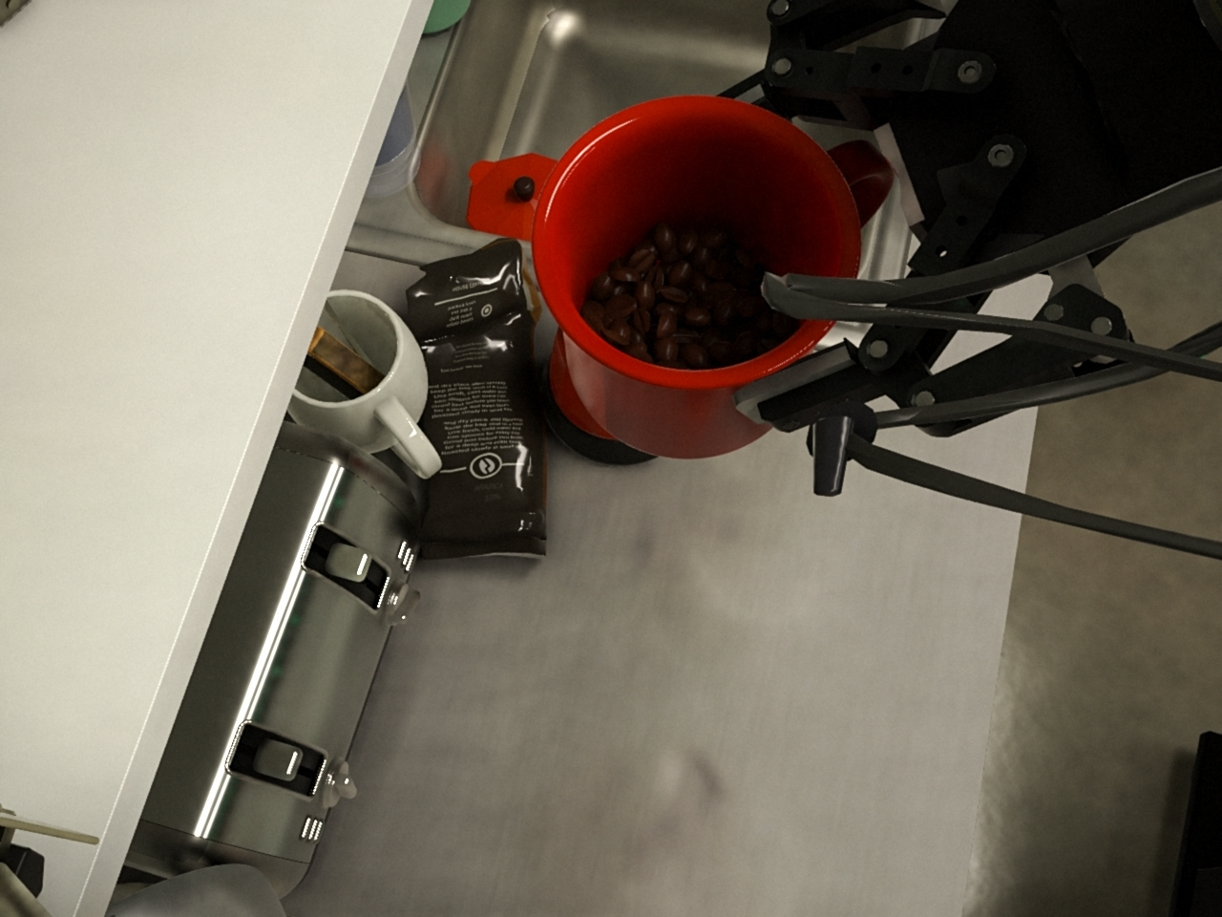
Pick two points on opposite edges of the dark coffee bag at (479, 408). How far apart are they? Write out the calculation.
Real size ≈ 21.7 cm
Edges: (471, 253), (487, 555)
Size in pixels = √((487 - 471)² + (555 - 253)²) = 302 px
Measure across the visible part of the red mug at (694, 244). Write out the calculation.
Real size ≈ 10.8 cm
Edges: (620, 440), (749, 103)
Size in pixels = √((749 - 620)² + (440 - 103)²) = 361 px
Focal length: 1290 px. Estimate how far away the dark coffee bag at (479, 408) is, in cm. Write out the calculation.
Distance from the camera = focal length · real size / size in pixels = 1290 · 21.7 / 302 = 92.7 cm
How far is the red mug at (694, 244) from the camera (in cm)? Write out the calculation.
Distance from the camera = focal length · real size / size in pixels = 1290 · 10.8 / 361 = 38.6 cm
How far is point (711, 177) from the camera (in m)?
0.396
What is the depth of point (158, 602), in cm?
37.8
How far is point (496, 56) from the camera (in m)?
1.162
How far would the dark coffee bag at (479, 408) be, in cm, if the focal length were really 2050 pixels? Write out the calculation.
Distance from the camera = focal length · real size / size in pixels = 2050 · 21.7 / 302 = 147.3 cm
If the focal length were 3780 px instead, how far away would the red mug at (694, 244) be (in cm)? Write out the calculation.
Distance from the camera = focal length · real size / size in pixels = 3780 · 10.8 / 361 = 113.1 cm
